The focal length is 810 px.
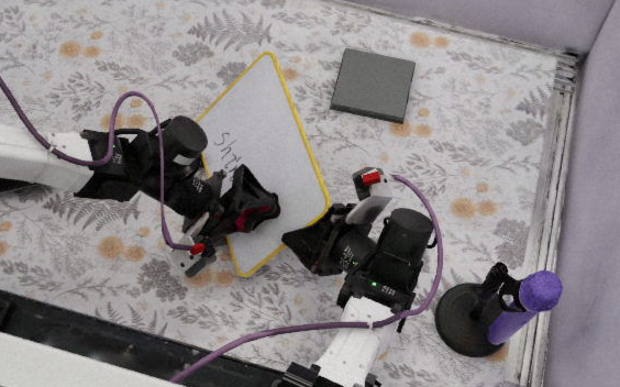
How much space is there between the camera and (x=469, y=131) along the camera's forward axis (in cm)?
141.0

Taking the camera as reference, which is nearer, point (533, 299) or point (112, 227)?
point (533, 299)

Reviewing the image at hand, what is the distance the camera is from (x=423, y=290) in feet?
4.144

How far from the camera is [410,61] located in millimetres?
1460

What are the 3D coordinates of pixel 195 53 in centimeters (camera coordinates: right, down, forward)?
(-20.9, -25.5, 147.2)

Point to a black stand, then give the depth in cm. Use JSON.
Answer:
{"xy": [466, 321], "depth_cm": 121.8}

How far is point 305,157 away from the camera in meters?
1.172

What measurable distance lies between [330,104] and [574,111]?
1.496 ft

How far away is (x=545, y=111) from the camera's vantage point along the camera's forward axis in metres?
1.436

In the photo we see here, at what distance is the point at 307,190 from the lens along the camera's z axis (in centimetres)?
116.1

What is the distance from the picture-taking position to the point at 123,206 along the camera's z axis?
4.317 feet

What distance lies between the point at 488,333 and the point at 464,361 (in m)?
0.063

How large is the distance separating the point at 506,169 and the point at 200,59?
0.574m

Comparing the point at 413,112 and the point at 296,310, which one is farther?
the point at 413,112

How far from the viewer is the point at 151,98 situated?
142.0 cm

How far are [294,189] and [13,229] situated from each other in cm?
46.5

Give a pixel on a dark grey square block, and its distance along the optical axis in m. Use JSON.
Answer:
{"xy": [353, 92], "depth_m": 1.421}

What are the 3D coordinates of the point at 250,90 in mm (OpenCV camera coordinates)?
(-94, -162, 1276)

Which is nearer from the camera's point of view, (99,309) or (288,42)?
(99,309)
